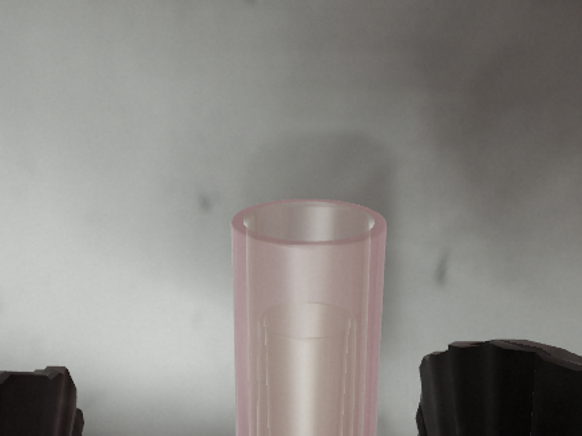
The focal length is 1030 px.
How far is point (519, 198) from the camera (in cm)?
10.8
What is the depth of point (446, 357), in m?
0.07
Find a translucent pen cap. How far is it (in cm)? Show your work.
Position in the image: (316, 399)
Endpoints: (234, 367), (378, 367)
Apparent span = 378 - 234 = 144 px
Real span ~ 1.4 cm
Depth = focal length * real span / apparent span = 1030 * 1.4 / 144 = 10.0 cm
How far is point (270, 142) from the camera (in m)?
0.11
